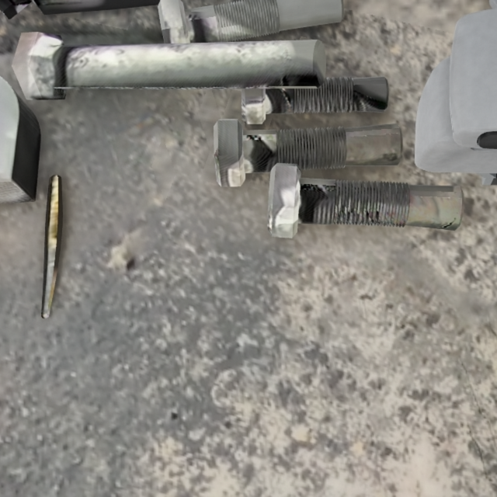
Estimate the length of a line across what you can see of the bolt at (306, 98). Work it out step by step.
Actual size: about 16.3 cm
Edge pixels: (241, 105), (388, 91)
Apparent size = sqrt((388 - 241)^2 + (105 - 91)^2) = 148 px
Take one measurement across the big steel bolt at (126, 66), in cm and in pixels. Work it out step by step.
Actual size: about 34.2 cm
Edge pixels: (11, 66), (326, 66)
Apparent size = 326 - 11 = 315 px
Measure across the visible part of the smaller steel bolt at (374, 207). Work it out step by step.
Actual size: about 20.0 cm
Edge pixels: (268, 199), (462, 215)
Apparent size = sqrt((462 - 268)^2 + (215 - 199)^2) = 195 px
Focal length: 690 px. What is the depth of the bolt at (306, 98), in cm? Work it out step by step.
Depth = focal length * actual size / apparent size = 690 * 16.3 / 148 = 76.0 cm
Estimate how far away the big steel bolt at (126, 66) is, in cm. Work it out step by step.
Depth = focal length * actual size / apparent size = 690 * 34.2 / 315 = 74.9 cm
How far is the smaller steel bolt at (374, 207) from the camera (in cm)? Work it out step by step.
Depth = focal length * actual size / apparent size = 690 * 20.0 / 195 = 70.8 cm
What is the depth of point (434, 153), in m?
0.374
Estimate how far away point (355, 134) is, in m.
0.736
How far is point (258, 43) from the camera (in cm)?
69.9
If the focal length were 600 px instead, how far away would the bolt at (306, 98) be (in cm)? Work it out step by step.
Depth = focal length * actual size / apparent size = 600 * 16.3 / 148 = 66.1 cm
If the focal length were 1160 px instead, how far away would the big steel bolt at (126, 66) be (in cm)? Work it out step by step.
Depth = focal length * actual size / apparent size = 1160 * 34.2 / 315 = 125.9 cm
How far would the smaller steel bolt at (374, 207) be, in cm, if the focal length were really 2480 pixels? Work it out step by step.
Depth = focal length * actual size / apparent size = 2480 * 20.0 / 195 = 254.4 cm
